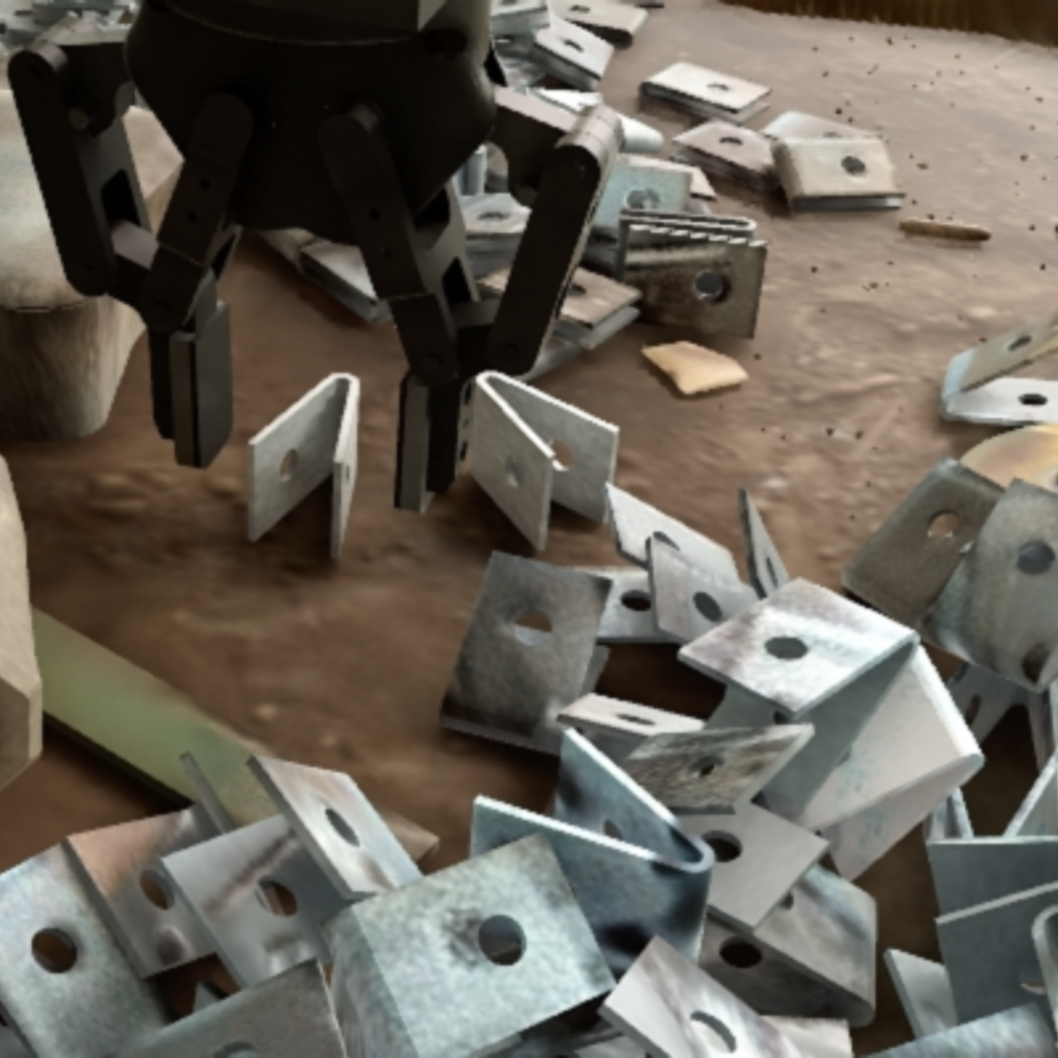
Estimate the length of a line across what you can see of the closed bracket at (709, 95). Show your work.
Real size ≈ 4.6 cm
Edge pixels: (651, 77), (764, 112)
Size in the image = sqrt((764 - 651)^2 + (112 - 77)^2) = 118 px
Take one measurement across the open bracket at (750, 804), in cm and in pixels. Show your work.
Real size ≈ 3.4 cm
Edge pixels: (705, 730), (798, 882)
Size in the image = sqrt((798 - 705)^2 + (882 - 730)^2) = 178 px
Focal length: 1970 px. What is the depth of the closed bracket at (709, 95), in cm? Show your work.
Distance from the camera = focal length * real size / size in the image = 1970 * 4.6 / 118 = 76.8 cm
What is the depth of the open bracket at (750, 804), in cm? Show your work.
Distance from the camera = focal length * real size / size in the image = 1970 * 3.4 / 178 = 37.6 cm
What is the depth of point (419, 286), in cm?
43.6
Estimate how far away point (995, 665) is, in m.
0.420
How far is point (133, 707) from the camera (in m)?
0.430
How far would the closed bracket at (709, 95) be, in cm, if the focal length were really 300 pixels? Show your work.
Distance from the camera = focal length * real size / size in the image = 300 * 4.6 / 118 = 11.7 cm
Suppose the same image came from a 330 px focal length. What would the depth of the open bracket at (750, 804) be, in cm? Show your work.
Distance from the camera = focal length * real size / size in the image = 330 * 3.4 / 178 = 6.3 cm
